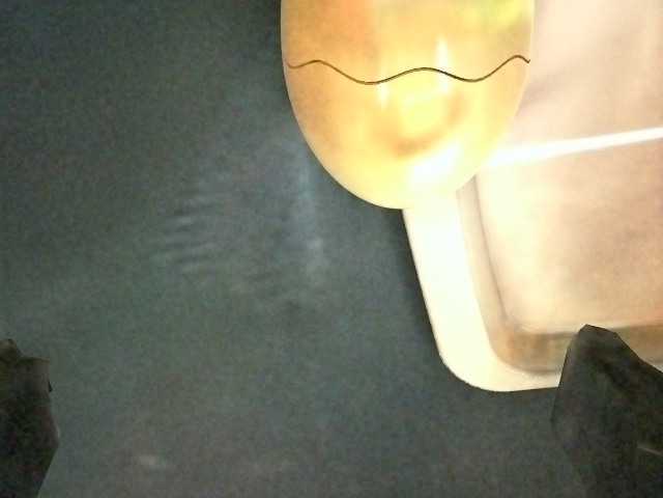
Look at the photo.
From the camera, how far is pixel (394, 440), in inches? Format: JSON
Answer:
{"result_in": 8.6}
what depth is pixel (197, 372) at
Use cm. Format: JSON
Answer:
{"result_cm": 20.6}
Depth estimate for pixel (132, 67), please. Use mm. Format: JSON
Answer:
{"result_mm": 163}
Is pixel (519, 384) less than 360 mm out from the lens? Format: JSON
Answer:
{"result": true}
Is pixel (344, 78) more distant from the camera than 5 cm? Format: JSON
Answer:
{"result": true}
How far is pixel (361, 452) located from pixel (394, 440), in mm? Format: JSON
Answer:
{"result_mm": 11}
